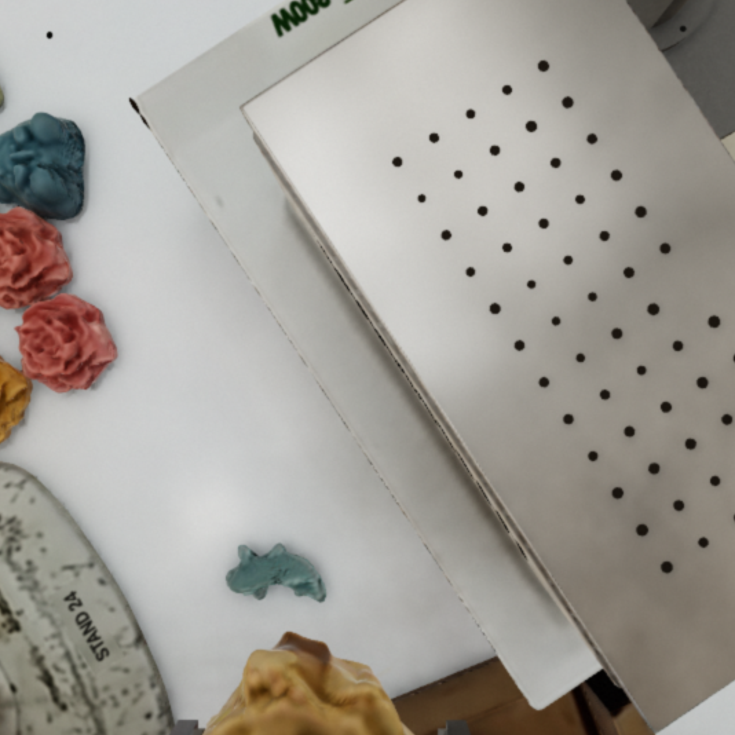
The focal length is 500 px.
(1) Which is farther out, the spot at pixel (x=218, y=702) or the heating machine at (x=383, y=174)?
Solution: the spot at pixel (x=218, y=702)
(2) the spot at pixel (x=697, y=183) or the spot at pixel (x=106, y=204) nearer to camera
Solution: the spot at pixel (x=697, y=183)
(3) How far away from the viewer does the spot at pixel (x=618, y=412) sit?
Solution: 11.3 cm
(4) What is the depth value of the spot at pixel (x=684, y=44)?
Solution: 67.4 cm
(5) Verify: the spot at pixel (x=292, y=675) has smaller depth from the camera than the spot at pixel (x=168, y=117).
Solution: yes
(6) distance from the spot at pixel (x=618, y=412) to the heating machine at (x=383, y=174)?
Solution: 7.7 cm
